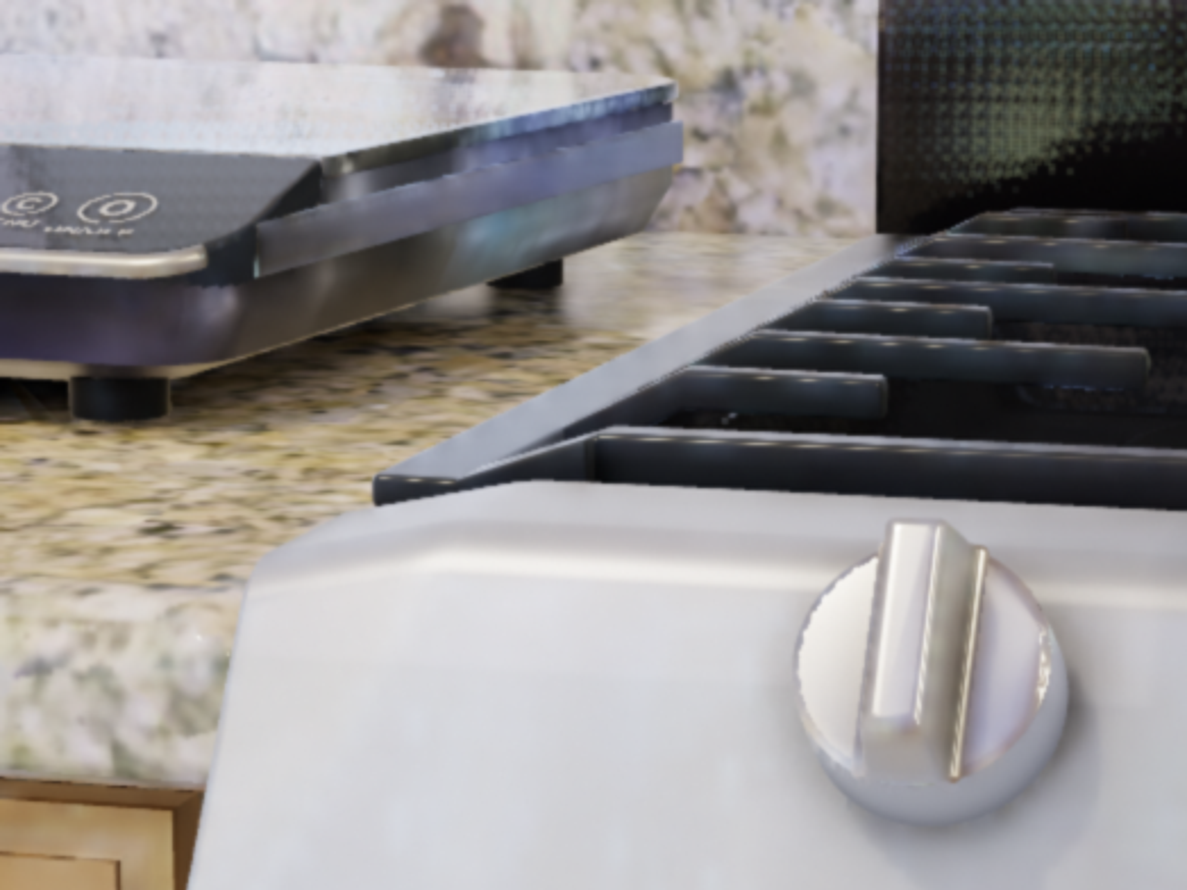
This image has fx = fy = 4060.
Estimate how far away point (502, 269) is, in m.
1.12
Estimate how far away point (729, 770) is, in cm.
69.6
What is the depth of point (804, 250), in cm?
133.5
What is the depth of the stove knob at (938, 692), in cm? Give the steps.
Actual size ≈ 4.7 cm
Endpoints: (826, 588), (1032, 780)
Size in the image = sqrt((1032 - 826)^2 + (780 - 588)^2) = 282 px
Depth = focal length * actual size / size in the image = 4060 * 4.7 / 282 = 67.7 cm
